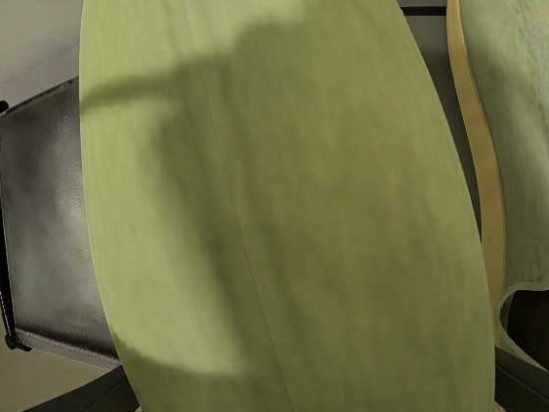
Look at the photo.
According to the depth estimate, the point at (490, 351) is 4.6 centimetres from the camera.
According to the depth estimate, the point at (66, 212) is 25.4 centimetres from the camera.
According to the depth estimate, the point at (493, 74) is 11.6 centimetres from the camera.
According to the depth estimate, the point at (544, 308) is 12.3 centimetres from the camera.
